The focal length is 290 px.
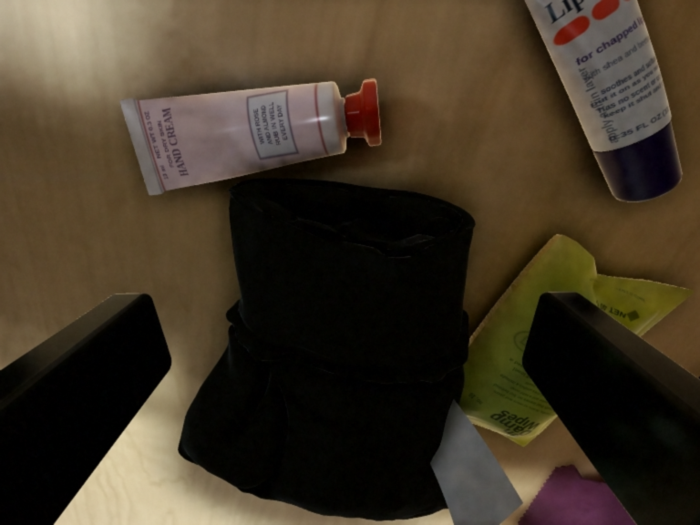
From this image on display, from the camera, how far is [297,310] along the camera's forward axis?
8.7cm

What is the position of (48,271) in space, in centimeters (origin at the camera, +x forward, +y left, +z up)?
(11.9, 12.2, -0.4)

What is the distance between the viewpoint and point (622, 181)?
0.092 m

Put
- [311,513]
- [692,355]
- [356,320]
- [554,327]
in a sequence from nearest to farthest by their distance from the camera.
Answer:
[554,327]
[356,320]
[692,355]
[311,513]

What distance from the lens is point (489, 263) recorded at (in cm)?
11.9

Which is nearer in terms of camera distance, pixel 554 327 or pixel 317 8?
pixel 554 327

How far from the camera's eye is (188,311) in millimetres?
127

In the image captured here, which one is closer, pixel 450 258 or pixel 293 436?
pixel 450 258

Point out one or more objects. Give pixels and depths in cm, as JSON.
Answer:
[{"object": "pink tube", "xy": [310, 118], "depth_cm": 8.0}, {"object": "white tube", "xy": [627, 105], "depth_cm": 8.0}, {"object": "black pouch", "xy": [311, 384], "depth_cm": 9.8}]

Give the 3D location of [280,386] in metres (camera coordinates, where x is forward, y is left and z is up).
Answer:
(0.102, 0.024, -0.043)

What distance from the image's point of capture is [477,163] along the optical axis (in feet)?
0.338

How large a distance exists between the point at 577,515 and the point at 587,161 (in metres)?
0.212

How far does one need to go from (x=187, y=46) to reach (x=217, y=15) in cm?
1.3

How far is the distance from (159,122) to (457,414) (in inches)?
5.27

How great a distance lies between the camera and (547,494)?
0.588 feet

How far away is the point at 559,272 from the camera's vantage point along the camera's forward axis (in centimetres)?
10.7

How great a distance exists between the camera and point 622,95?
0.080 meters

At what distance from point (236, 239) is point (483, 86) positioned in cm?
9.2
